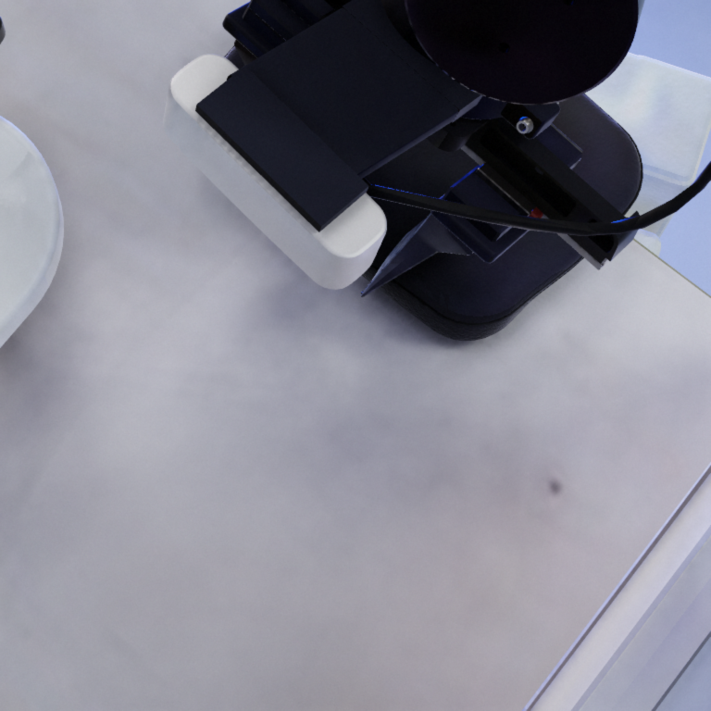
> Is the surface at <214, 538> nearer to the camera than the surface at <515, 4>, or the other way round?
The surface at <515, 4>
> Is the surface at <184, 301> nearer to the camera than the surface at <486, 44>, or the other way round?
The surface at <486, 44>
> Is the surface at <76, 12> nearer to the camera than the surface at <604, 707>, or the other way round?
The surface at <604, 707>
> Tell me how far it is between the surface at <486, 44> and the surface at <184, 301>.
Approximately 23.2 centimetres
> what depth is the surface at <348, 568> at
Approximately 66.8 centimetres
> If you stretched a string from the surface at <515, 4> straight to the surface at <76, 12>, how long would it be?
Approximately 28.4 centimetres
